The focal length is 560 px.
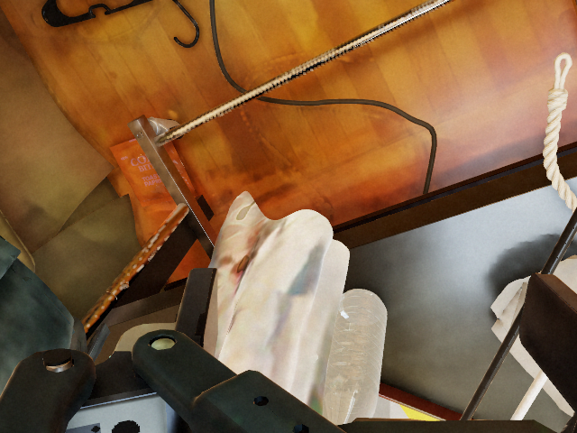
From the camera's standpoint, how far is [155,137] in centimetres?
100.9

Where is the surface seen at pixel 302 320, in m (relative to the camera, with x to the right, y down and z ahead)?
(0.011, 0.083, 0.449)

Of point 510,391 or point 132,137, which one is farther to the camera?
point 132,137

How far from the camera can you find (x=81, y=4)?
102.0 cm

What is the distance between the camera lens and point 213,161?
1114mm

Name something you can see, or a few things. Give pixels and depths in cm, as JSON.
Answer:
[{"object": "twisted rope", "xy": [550, 163], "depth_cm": 50.8}, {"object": "clothes rack", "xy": [166, 170], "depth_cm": 102.0}, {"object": "hanger", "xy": [58, 16], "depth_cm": 103.6}]

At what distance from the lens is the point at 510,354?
0.63 metres

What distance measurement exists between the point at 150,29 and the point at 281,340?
77.0 centimetres

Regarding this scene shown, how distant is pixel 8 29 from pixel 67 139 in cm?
22.4

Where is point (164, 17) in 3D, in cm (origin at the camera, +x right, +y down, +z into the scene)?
(-22.0, -35.3, 99.8)

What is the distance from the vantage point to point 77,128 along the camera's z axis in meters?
1.15

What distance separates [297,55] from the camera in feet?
3.21

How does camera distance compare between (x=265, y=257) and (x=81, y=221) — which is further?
(x=81, y=221)

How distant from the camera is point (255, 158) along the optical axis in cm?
109.1

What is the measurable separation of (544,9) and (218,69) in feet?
1.78

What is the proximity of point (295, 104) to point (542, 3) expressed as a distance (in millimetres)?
421

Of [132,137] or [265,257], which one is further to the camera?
[132,137]

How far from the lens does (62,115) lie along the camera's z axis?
111.4cm
